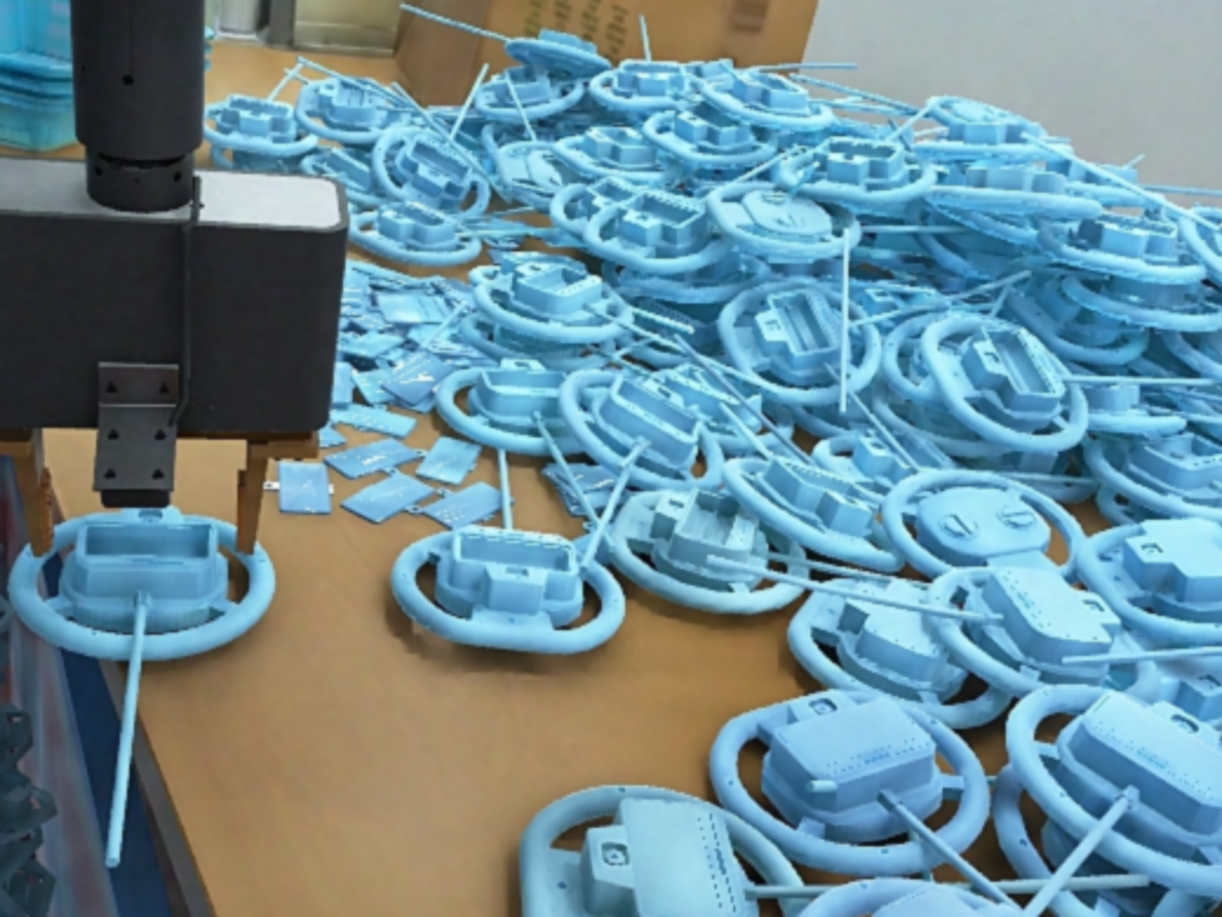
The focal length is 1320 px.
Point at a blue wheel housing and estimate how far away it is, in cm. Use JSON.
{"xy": [894, 784], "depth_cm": 48.8}
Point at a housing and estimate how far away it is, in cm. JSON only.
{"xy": [633, 92], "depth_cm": 109.8}
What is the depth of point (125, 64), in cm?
41.7
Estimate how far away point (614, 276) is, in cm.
98.7
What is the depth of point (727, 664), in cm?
58.6
